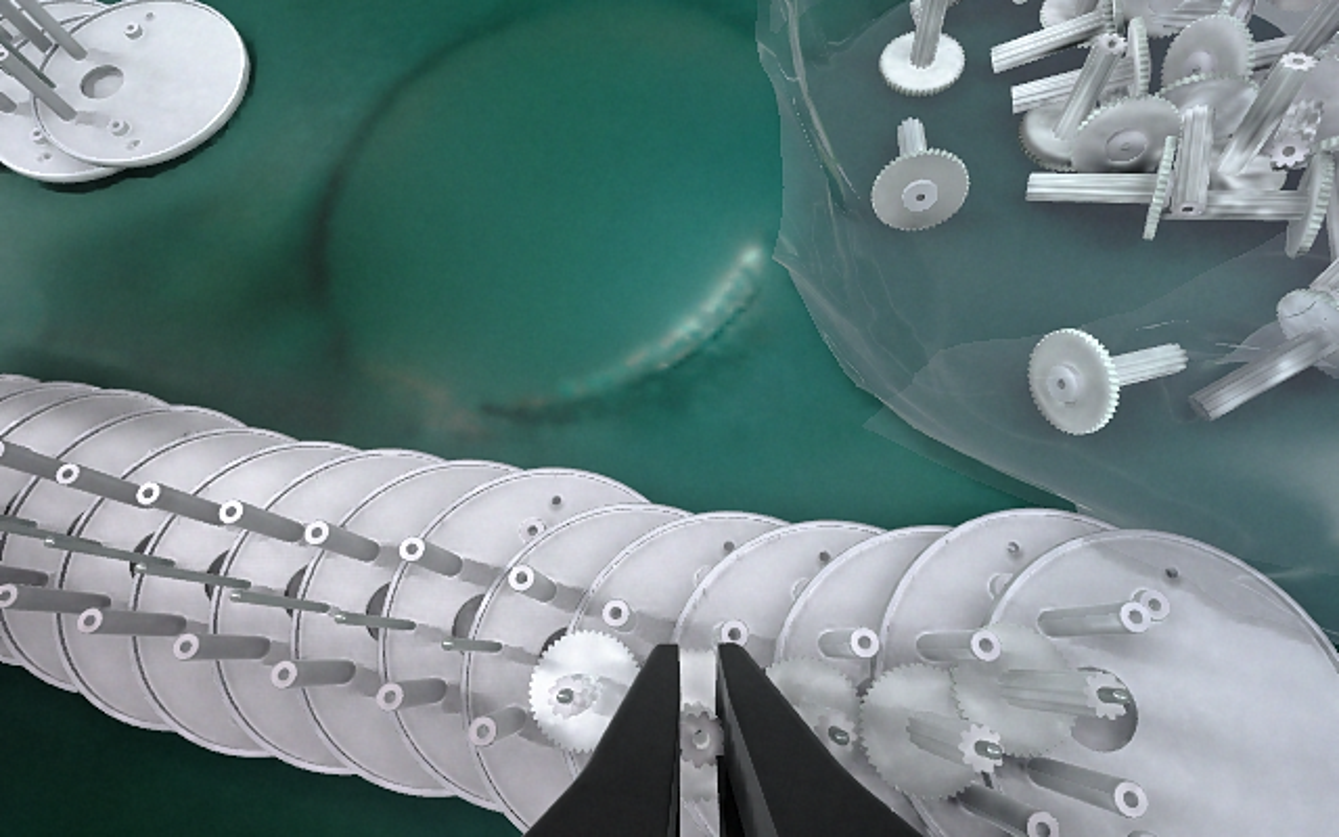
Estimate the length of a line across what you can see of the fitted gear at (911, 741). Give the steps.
True size ≈ 1.7 cm
Edge pixels: (874, 771), (956, 707)
Size in pixels = √((956 − 874)² + (771 − 707)²) = 104 px
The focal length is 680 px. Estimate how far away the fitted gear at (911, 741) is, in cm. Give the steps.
Depth = focal length × true size ÷ size in pixels = 680 × 1.7 ÷ 104 = 11.1 cm
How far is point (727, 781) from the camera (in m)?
0.078
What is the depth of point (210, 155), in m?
0.211
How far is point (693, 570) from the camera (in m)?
0.135
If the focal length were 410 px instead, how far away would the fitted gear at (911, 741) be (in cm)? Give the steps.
Depth = focal length × true size ÷ size in pixels = 410 × 1.7 ÷ 104 = 6.7 cm
